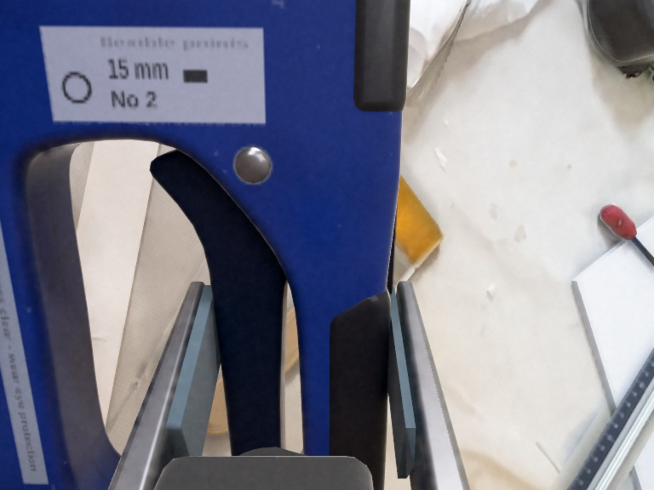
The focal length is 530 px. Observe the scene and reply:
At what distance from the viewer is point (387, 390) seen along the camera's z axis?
5.28 inches

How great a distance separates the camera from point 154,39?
10.9 cm

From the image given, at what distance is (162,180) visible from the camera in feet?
0.404

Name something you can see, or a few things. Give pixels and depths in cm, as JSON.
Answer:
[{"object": "red screwdriver", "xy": [621, 219], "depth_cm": 35.7}]

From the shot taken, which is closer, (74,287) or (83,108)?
(83,108)

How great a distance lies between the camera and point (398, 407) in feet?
0.386

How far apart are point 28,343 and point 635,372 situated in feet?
1.313

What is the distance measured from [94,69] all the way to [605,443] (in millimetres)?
391

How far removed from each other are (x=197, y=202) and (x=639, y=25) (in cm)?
33.3

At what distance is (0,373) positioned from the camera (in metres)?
0.134

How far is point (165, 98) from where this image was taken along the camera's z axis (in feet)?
0.368

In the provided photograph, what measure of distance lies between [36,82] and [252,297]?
0.067m

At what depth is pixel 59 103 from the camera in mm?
113

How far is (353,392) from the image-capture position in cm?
13.2

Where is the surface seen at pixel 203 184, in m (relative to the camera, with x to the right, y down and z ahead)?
(-0.029, -0.014, 0.123)

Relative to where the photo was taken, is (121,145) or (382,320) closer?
(382,320)

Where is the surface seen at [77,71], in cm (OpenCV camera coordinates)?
(-5.3, -3.7, 11.1)

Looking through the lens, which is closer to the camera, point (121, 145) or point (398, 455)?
point (398, 455)
